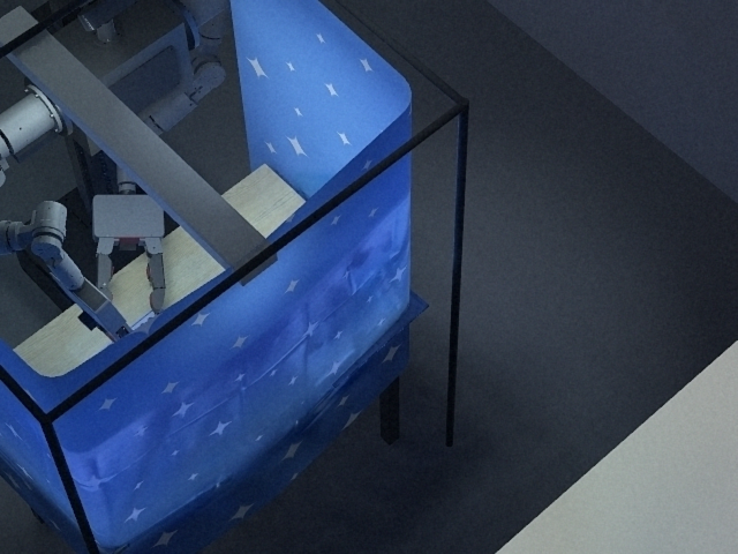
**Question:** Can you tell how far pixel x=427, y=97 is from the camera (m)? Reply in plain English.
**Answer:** Pixel x=427, y=97 appears at a camera distance of 5.82 metres.

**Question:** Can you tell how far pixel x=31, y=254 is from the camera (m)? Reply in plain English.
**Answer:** Pixel x=31, y=254 appears at a camera distance of 5.04 metres.

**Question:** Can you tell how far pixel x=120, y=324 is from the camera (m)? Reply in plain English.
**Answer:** Pixel x=120, y=324 appears at a camera distance of 4.03 metres.

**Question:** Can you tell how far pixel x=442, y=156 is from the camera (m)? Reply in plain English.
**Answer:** Pixel x=442, y=156 appears at a camera distance of 5.70 metres.

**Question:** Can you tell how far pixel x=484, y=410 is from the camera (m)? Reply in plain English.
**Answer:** Pixel x=484, y=410 appears at a camera distance of 5.23 metres.

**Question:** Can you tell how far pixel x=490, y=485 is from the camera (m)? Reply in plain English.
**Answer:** Pixel x=490, y=485 appears at a camera distance of 5.10 metres.

